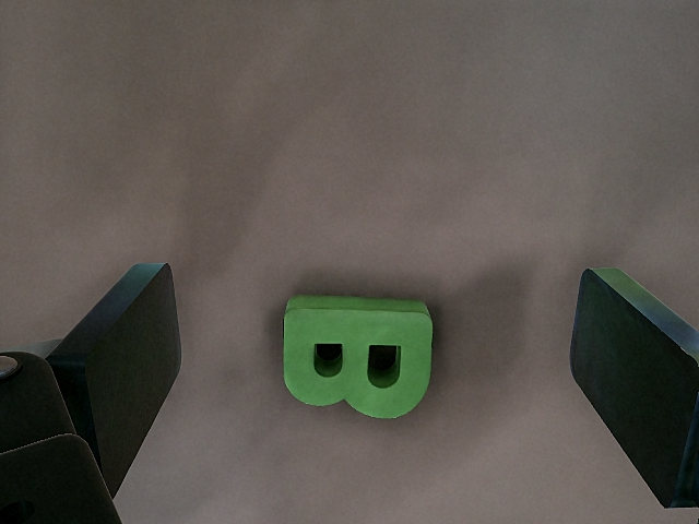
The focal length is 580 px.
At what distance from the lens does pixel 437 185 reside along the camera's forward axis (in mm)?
119

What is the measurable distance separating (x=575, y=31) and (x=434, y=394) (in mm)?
81

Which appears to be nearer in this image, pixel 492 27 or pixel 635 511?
pixel 492 27

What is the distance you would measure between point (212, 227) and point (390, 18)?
0.054 metres

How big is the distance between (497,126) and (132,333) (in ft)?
0.256

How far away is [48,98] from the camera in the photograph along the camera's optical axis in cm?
11.3

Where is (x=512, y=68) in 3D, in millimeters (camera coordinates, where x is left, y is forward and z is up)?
(-32, 112, 38)

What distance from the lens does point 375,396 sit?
12.3 centimetres

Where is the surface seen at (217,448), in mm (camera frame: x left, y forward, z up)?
(31, 136, -44)

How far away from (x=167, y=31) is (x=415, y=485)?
114mm

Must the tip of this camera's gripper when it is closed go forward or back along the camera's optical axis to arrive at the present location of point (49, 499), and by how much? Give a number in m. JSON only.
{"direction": "back", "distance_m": 0.077}

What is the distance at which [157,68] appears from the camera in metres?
0.112

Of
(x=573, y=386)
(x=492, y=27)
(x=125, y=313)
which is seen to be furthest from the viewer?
(x=573, y=386)

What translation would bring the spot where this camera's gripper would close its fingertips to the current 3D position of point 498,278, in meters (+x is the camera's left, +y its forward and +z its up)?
(-0.028, 0.008, 0.003)

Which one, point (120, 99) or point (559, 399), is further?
point (559, 399)

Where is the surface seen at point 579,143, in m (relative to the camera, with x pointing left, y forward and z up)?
(-0.046, 0.117, 0.024)

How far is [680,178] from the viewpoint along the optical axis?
0.119 m

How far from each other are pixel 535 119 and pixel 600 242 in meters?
0.030

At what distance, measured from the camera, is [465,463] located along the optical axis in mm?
138

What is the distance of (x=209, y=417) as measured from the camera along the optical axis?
0.438ft

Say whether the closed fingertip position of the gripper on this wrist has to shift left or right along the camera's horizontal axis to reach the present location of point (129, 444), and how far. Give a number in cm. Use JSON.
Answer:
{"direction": "left", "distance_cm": 3.6}

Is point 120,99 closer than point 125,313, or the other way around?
point 125,313

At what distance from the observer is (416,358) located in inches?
4.76

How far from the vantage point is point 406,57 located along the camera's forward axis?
0.112m

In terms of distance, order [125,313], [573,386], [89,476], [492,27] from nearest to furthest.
[89,476]
[125,313]
[492,27]
[573,386]

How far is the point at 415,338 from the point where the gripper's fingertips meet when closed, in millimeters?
14
